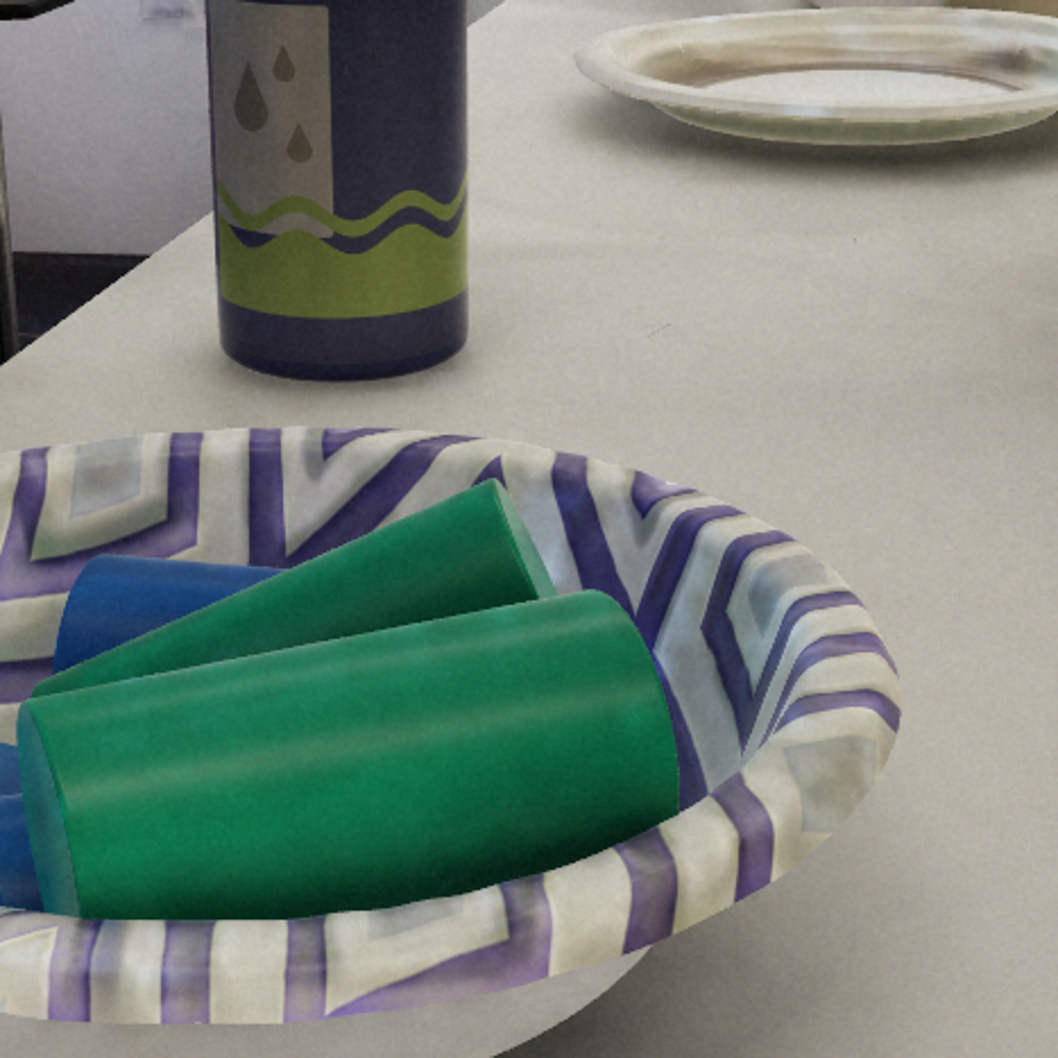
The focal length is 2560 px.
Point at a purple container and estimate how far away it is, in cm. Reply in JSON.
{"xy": [297, 143], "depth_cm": 48.3}
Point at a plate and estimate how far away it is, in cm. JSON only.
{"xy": [898, 80], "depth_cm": 73.8}
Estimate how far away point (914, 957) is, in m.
0.297
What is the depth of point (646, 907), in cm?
23.9
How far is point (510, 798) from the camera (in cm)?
24.4
